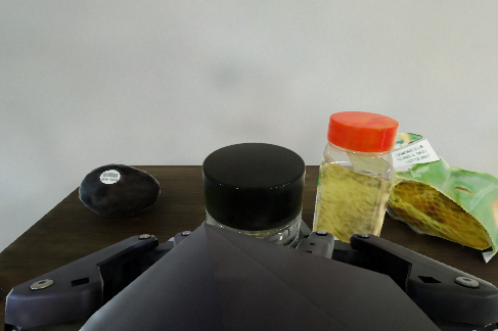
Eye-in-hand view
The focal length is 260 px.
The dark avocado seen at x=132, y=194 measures 6.2 cm across.
